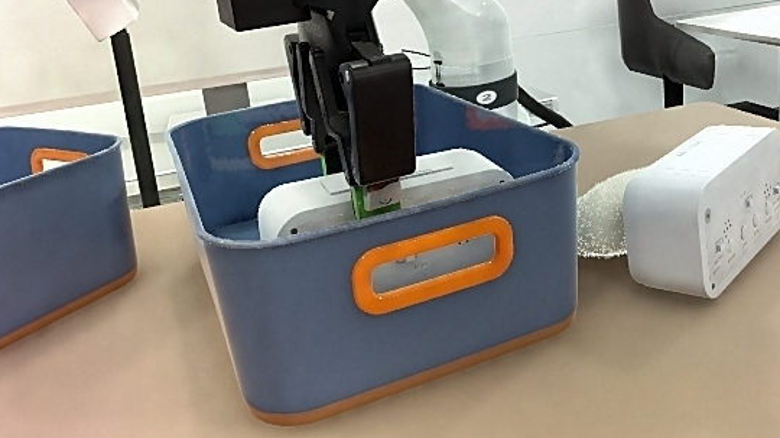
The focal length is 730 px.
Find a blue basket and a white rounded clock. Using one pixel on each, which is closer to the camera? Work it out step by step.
Blue basket: at (315, 360), depth ≈ 33.2 cm
White rounded clock: at (678, 239), depth ≈ 40.0 cm
Compare the depths: 33.2 < 40.0
Closer to the camera: blue basket
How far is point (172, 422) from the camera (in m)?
0.353
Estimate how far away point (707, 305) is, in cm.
40.9
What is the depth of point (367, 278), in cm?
32.9
